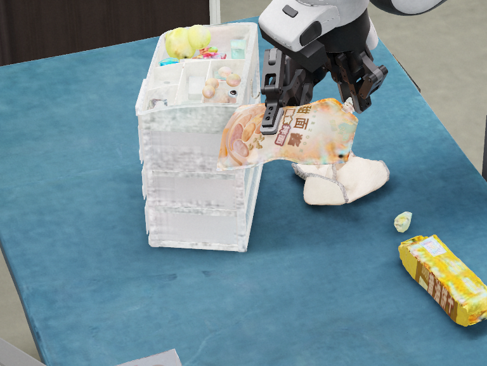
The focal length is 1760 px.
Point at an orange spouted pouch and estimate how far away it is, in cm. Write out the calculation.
Location: (335, 129)
Endpoints: (222, 137), (355, 129)
Span in pixels = √((355 − 222)² + (137 − 129)²) = 133 px
Real span ≈ 17.2 cm
Distance from the camera = focal length × real span / span in pixels = 1760 × 17.2 / 133 = 227.6 cm
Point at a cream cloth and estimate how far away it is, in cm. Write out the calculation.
Location: (335, 190)
Endpoints: (304, 186), (387, 168)
Span in pixels = √((387 − 304)² + (186 − 168)²) = 85 px
Real span ≈ 12.6 cm
Distance from the camera = focal length × real span / span in pixels = 1760 × 12.6 / 85 = 260.9 cm
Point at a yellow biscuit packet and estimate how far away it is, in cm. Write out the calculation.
Location: (433, 260)
Endpoints: (431, 296), (465, 265)
Span in pixels = √((465 − 431)² + (296 − 265)²) = 46 px
Real span ≈ 6.2 cm
Distance from the camera = focal length × real span / span in pixels = 1760 × 6.2 / 46 = 237.2 cm
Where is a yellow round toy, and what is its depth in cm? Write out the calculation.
Location: (199, 36)
Endpoints: (166, 48), (211, 35)
Span in pixels = √((211 − 166)² + (48 − 35)²) = 47 px
Real span ≈ 6.5 cm
Distance from the camera = focal length × real span / span in pixels = 1760 × 6.5 / 47 = 243.4 cm
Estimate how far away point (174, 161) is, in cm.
238.6
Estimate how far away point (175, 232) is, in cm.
245.9
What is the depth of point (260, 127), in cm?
216.8
